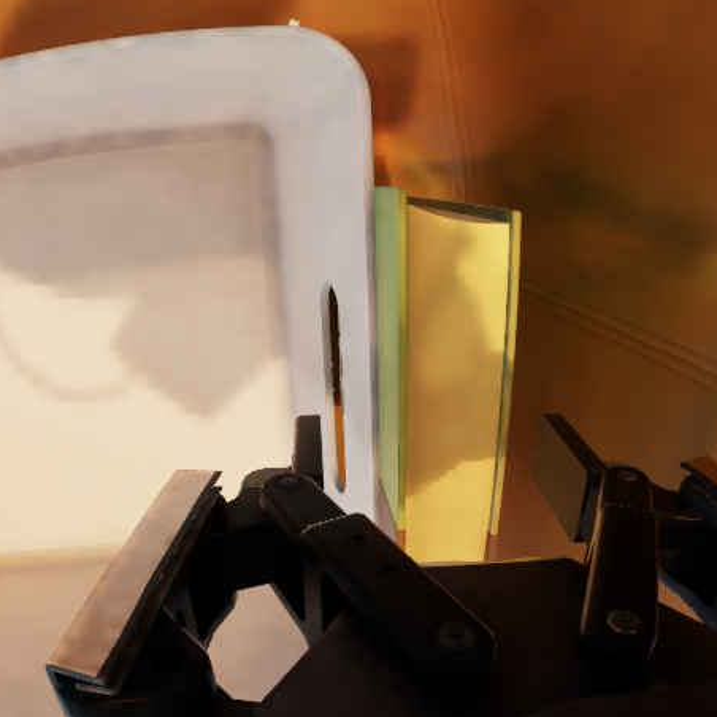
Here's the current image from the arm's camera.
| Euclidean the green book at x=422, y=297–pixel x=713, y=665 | 121 millimetres. |
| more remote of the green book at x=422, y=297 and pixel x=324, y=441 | Pixel x=324, y=441. |
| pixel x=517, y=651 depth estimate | 76 millimetres. |
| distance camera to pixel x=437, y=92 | 305 millimetres. |
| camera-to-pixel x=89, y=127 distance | 266 millimetres. |
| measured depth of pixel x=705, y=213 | 190 millimetres. |
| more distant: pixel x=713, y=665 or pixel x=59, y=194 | Pixel x=59, y=194. |
